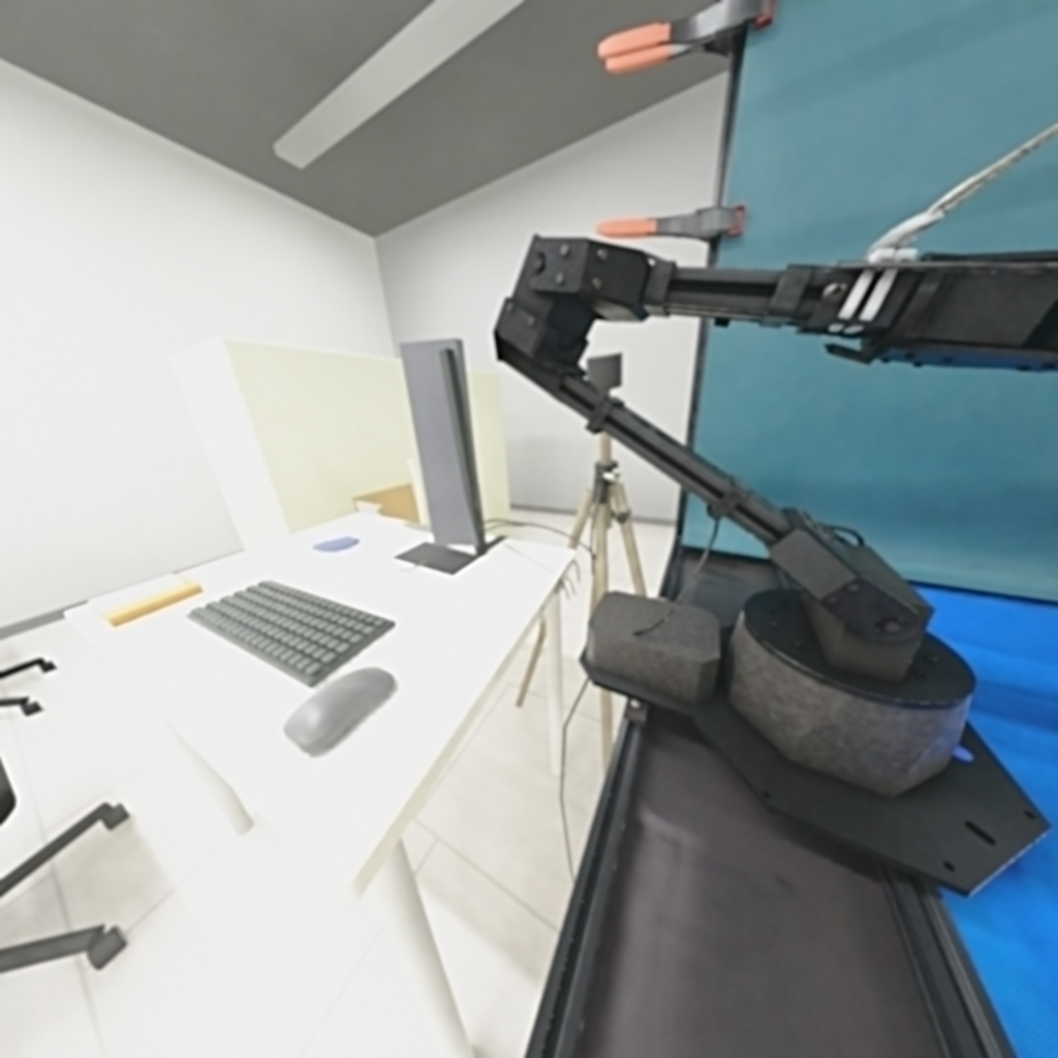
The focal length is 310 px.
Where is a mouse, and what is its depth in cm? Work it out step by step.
Position in the image: (352, 697)
Endpoints: (322, 687), (352, 722)
Size in the image = √((352 - 322)² + (722 - 687)²) = 46 px
True size ≈ 5.1 cm
Distance from the camera = focal length × true size / size in the image = 310 × 5.1 / 46 = 34.4 cm
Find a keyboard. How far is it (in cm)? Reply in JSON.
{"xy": [335, 629], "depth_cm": 46.9}
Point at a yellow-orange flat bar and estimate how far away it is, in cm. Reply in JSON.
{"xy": [116, 617], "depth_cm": 53.0}
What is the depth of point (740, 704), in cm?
26.0
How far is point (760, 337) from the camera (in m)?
0.500
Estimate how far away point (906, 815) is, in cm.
19.3
